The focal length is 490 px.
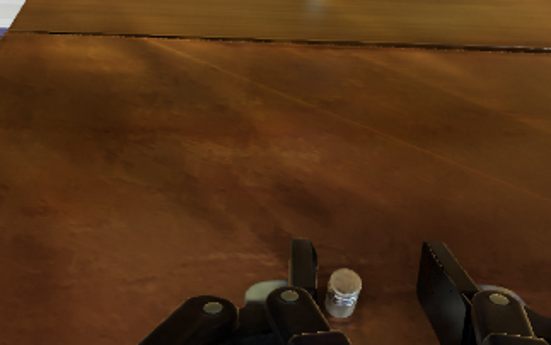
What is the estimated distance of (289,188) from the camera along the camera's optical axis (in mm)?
211

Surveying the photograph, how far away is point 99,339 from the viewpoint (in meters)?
0.164

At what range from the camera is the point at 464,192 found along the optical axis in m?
0.213

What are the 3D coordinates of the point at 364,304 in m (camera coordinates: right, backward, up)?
(0.033, -0.175, -0.049)

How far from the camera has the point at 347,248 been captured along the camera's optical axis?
0.191 metres

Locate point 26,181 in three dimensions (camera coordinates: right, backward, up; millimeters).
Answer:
(-103, -210, -5)

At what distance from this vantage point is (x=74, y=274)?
0.593ft

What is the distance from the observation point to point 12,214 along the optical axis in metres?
0.199

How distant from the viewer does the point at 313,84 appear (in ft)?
0.855

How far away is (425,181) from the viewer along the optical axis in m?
0.216

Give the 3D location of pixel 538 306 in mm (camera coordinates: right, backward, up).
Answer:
(99, -175, -50)

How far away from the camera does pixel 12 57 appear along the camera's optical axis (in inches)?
10.53
